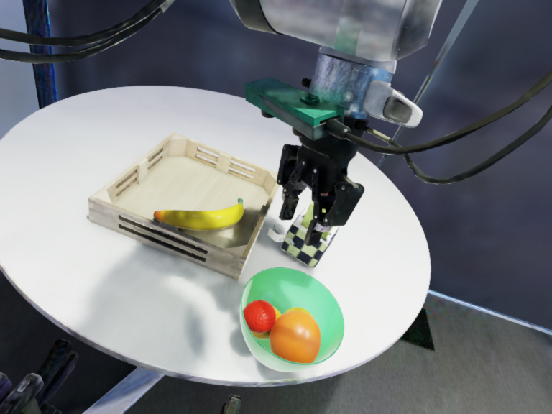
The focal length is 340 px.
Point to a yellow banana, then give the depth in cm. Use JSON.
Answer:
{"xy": [172, 218], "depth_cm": 60.9}

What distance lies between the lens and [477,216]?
5.045 ft

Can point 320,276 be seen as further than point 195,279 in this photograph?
Yes

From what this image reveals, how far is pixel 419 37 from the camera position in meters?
0.262

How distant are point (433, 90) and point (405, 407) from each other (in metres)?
1.216

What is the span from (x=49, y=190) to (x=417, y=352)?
5.072 ft

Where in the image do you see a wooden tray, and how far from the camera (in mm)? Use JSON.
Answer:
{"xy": [130, 204], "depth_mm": 642}

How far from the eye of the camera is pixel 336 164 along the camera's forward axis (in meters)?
0.393

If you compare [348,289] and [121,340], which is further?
[348,289]

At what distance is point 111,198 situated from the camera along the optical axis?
61.2 cm

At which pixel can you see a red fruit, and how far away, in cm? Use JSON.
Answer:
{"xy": [258, 315], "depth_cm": 43.4}

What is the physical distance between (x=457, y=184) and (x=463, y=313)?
78.0cm

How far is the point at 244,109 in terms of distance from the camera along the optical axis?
3.773 ft

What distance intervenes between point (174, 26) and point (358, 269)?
1.146 m

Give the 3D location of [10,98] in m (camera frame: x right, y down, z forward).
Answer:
(-1.012, -0.415, 1.280)

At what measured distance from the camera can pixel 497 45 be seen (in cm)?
114.3

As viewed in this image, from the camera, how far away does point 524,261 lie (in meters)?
1.642

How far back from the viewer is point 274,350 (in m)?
0.428

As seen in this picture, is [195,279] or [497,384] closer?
[195,279]

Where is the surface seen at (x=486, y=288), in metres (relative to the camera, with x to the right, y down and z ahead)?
(1.117, 0.432, 1.779)
